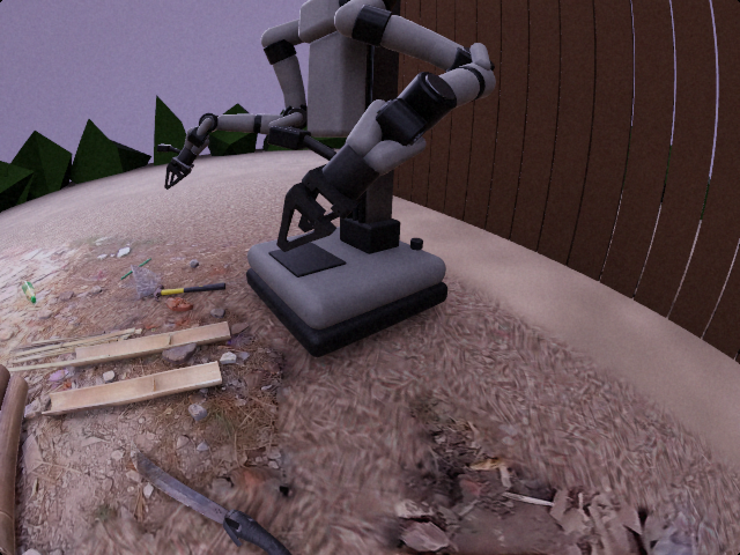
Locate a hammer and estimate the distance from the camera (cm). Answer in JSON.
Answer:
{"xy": [160, 293], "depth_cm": 100.4}

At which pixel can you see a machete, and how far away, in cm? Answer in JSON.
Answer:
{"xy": [241, 520], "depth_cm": 35.4}

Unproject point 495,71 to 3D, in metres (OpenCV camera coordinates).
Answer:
(0.732, -1.204, 1.481)

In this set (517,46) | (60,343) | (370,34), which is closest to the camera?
(370,34)

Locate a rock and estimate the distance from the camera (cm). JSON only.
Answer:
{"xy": [184, 353], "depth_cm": 72.4}

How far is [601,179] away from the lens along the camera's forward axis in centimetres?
114.0

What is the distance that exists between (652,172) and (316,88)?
134.1cm

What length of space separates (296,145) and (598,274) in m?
1.50

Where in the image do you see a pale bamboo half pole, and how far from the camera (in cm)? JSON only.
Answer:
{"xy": [131, 392], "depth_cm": 58.6}

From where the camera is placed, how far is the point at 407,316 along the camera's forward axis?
34.52 inches

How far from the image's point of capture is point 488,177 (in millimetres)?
1762

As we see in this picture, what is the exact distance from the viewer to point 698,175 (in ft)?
2.35

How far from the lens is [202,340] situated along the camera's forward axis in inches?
30.42

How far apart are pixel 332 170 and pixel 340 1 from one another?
1.826 ft

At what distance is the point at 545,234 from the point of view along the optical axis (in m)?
1.50

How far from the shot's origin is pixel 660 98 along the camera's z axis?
29.96 inches

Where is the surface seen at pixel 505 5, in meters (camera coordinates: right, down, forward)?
(0.782, -1.567, 1.231)

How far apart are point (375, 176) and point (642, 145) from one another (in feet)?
4.45

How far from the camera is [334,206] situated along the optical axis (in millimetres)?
335

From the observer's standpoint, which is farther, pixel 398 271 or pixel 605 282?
pixel 605 282

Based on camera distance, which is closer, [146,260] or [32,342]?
[32,342]
